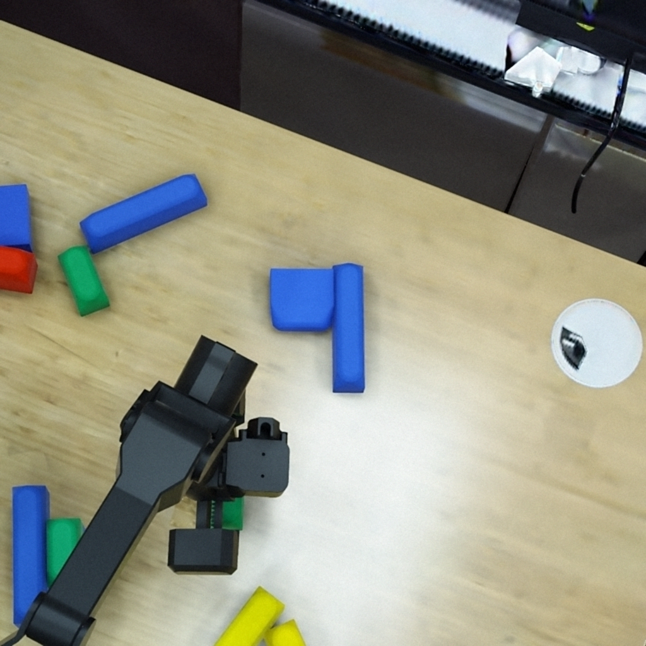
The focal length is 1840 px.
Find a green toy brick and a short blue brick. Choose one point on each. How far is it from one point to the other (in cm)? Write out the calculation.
Green toy brick: at (81, 287), depth ~ 182.6 cm
Short blue brick: at (296, 289), depth ~ 184.5 cm
Offset across the image ~ 21.4 cm
Depth offset = 184.5 - 182.6 = 1.9 cm
Distance = sqrt(offset across the image**2 + depth offset**2) = sqrt(21.4**2 + 1.9**2) = 21.5 cm
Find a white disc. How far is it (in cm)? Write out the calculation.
Pixel: (607, 349)
Edges: (553, 342), (640, 342)
Size in pixels = 640 - 553 = 87 px
Actual size ~ 8.9 cm
Depth = focal length * actual size / size in pixels = 1840 * 8.9 / 87 = 188.2 cm
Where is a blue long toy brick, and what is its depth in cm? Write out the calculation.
Pixel: (96, 227)
Edges: (84, 237), (201, 187)
Size in pixels = sqrt((201 - 84)**2 + (237 - 187)**2) = 127 px
Actual size ~ 12.8 cm
Depth = focal length * actual size / size in pixels = 1840 * 12.8 / 127 = 185.4 cm
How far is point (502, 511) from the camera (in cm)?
182.8
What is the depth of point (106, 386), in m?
1.84
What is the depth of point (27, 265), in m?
1.82
